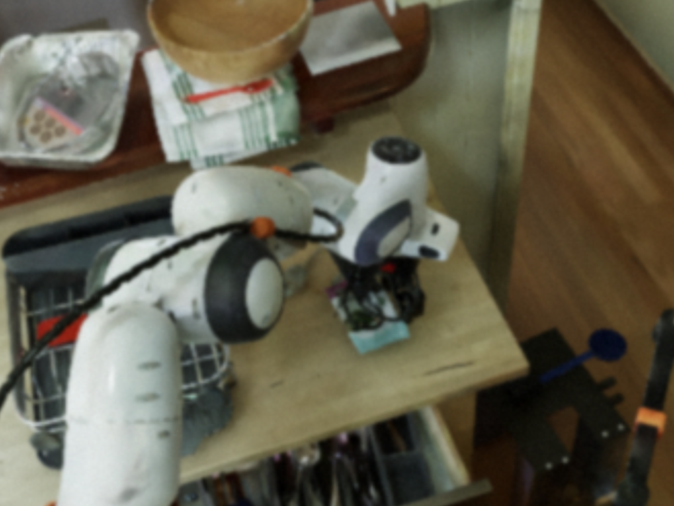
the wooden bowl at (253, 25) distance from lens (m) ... 1.8
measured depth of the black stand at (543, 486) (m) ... 2.1
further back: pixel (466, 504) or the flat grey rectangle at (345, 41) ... flat grey rectangle at (345, 41)
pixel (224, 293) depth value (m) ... 0.9
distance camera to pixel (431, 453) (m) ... 1.6
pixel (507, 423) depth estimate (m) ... 2.1
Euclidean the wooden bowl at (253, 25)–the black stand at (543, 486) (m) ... 1.1
